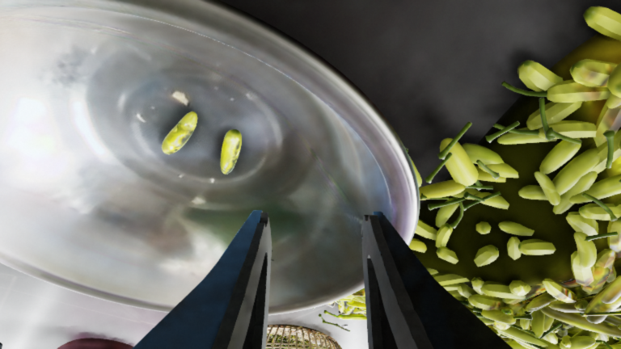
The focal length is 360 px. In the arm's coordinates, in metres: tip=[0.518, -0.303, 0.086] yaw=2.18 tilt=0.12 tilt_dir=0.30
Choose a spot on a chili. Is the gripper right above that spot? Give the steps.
Chili: at (607, 294)
Going straight down, the gripper lands at: (320, 97)
Gap right in the image ~ 0.187 m
Gap up in the image ~ -0.127 m
Image right, in the arm's axes = (cos(yaw), sin(yaw)) = (cos(2.18), sin(2.18)) = (-0.572, 0.820)
Image up, in the arm's axes = (-sin(yaw), cos(yaw)) = (-0.820, -0.572)
Move = gap right * image right + gap up * image up = 0.187 * (-0.572, 0.820) + (-0.127) * (-0.820, -0.572) = (-0.003, 0.226) m
Target = tip + move = (0.518, -0.303) + (-0.003, 0.226) = (0.515, -0.077) m
Distance to move = sqrt((-0.003)**2 + 0.226**2) = 0.226 m
Lined up (within 0.02 m)? 0.226 >= 0.02, so no
